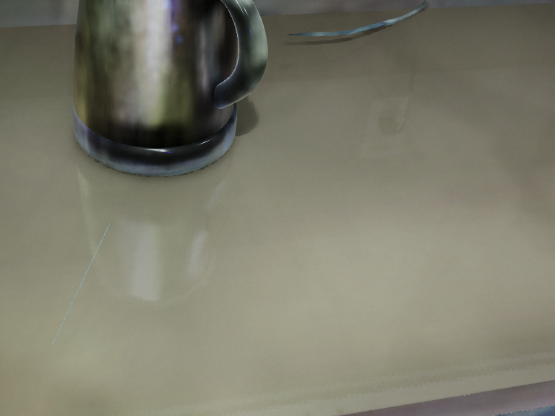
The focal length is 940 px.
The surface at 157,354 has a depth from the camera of 785 mm.
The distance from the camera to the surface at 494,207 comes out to 978 mm.
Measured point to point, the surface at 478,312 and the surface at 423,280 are 60 mm apart.
